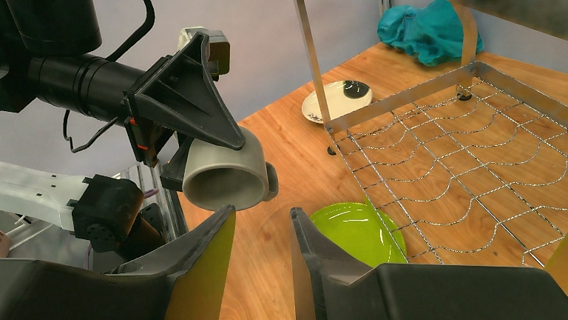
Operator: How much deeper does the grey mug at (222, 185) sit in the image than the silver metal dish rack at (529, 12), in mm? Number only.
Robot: 188
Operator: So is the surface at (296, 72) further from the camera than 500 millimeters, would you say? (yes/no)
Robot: Yes
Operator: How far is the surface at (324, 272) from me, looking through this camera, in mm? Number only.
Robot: 71
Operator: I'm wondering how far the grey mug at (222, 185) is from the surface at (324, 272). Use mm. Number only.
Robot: 212
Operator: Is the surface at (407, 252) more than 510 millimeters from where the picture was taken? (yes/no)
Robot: No
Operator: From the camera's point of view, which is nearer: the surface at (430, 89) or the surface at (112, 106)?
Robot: surface at (112, 106)
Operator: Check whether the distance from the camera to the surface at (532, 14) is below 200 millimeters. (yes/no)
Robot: Yes
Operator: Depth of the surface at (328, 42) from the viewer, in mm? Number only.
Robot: 832
